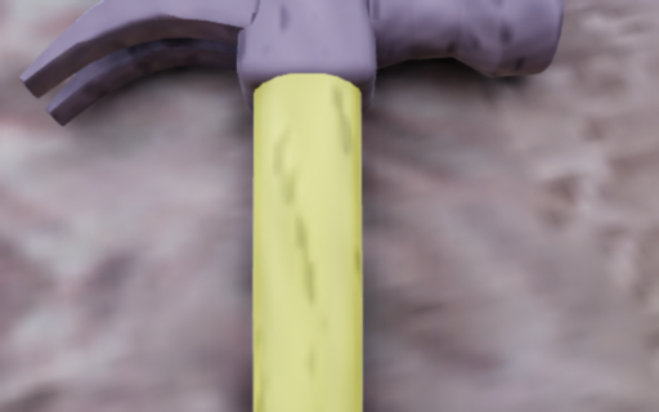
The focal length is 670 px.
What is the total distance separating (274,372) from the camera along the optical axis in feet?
0.373

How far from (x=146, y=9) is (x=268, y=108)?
0.106ft

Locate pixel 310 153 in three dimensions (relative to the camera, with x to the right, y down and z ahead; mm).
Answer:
(-4, -10, 125)

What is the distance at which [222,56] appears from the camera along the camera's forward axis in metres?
0.146

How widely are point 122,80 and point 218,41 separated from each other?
0.077 ft

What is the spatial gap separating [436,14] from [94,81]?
0.242 ft

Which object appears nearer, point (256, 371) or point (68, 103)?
point (256, 371)

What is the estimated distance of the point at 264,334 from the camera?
11.6cm

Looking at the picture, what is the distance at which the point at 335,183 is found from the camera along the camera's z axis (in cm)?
12.4

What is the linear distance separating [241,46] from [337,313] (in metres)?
0.056

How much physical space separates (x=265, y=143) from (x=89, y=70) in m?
0.046

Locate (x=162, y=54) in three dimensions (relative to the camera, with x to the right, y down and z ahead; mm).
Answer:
(-36, -33, 146)

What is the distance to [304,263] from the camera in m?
0.119

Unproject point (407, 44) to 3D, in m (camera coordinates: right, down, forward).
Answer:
(0.016, -0.034, 0.139)

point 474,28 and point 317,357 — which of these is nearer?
point 317,357

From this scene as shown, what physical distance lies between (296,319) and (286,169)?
0.092 ft

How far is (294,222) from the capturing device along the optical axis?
4.77 inches

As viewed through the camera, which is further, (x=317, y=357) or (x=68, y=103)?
(x=68, y=103)

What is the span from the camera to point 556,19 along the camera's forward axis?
13.3 centimetres

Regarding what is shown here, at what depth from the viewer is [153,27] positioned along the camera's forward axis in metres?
0.136

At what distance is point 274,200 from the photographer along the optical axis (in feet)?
0.404
